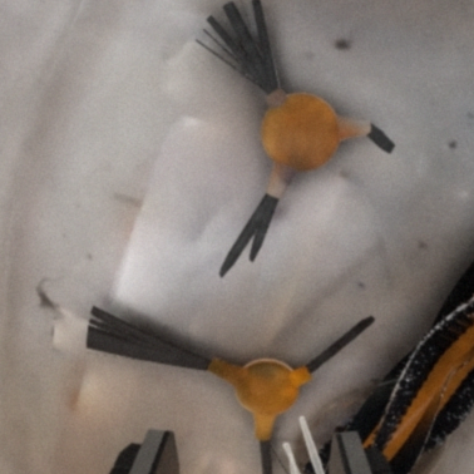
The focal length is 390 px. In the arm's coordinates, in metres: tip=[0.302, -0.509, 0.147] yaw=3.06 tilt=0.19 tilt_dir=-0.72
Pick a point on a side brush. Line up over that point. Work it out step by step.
Side brush: pixel (252, 381)
Where the gripper would land: (276, 391)
Error right in the image ≈ -0.010 m
Error up in the image ≈ 0.003 m
Image right, in the arm's axes = (cos(yaw), sin(yaw)) = (cos(3.06), sin(3.06)) = (-0.997, 0.082)
Image up, in the arm's axes = (-sin(yaw), cos(yaw)) = (-0.082, -0.997)
Move = error right × image right + error up × image up = -0.010 × (-0.997, 0.082) + 0.003 × (-0.082, -0.997) = (0.010, -0.004) m
New position = tip + move = (0.302, -0.509) + (0.010, -0.004) = (0.312, -0.513) m
Length of the move = √(0.010² + (-0.004)²) = 0.011 m
Lined up before moving (within 0.02 m)? 0.011 < 0.02, so yes
